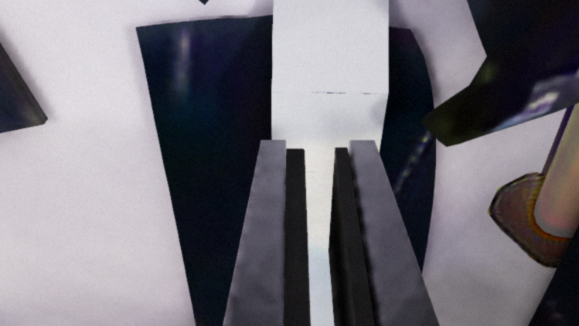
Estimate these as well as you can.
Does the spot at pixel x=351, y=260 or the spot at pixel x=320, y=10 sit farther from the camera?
The spot at pixel x=320, y=10

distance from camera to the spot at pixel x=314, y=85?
About 9.4 cm

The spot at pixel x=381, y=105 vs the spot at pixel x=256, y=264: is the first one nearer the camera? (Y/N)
N

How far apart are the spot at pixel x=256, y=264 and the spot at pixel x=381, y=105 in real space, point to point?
About 4.7 cm

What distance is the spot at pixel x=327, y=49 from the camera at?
About 9.4 cm

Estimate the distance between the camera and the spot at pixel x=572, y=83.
About 8.1 cm

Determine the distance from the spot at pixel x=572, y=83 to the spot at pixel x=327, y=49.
About 4.2 cm

